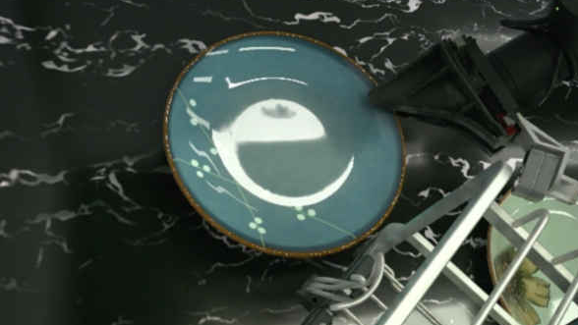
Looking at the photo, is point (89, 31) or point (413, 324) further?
point (89, 31)

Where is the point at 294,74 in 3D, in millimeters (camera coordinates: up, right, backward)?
(84, 5, -521)

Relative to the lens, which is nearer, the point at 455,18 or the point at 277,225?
the point at 277,225

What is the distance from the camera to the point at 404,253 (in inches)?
20.19

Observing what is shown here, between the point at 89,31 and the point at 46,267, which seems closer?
the point at 46,267

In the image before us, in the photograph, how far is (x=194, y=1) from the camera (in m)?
0.572

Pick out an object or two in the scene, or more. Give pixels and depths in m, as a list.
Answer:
- blue plate (247, 112): 0.496 m
- silver metal dish rack (317, 297): 0.400 m

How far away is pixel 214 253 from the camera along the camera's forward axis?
18.39 inches

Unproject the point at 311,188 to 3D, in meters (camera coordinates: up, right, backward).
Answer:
(-0.022, 0.019, -0.484)

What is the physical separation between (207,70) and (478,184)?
0.274 metres

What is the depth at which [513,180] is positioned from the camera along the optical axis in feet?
1.911

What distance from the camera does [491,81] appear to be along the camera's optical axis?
46.1 cm

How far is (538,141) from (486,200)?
0.729ft

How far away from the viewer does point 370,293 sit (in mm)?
345

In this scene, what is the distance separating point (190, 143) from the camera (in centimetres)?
45.9

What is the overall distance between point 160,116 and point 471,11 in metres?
0.407

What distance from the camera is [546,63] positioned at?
46.2 cm

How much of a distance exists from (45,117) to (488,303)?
394 mm
